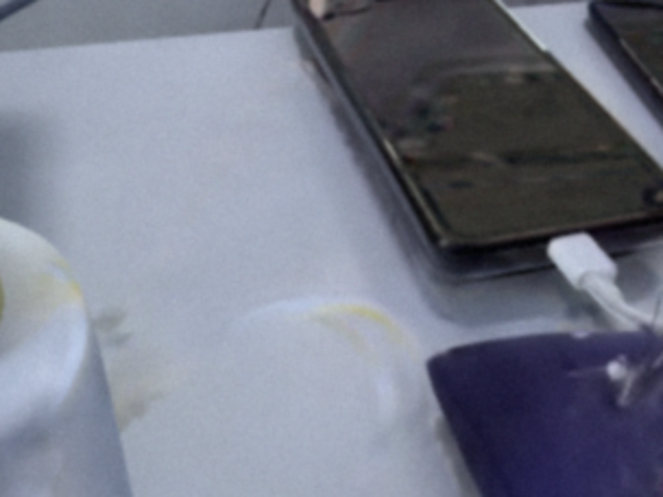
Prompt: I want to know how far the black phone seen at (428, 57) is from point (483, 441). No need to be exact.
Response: approx. 16 centimetres

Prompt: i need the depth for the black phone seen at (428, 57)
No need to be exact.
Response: approx. 31 centimetres

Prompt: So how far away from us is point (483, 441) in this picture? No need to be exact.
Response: approx. 20 centimetres

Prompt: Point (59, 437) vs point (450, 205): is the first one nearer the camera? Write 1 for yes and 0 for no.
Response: 1

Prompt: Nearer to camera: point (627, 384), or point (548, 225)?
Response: point (627, 384)

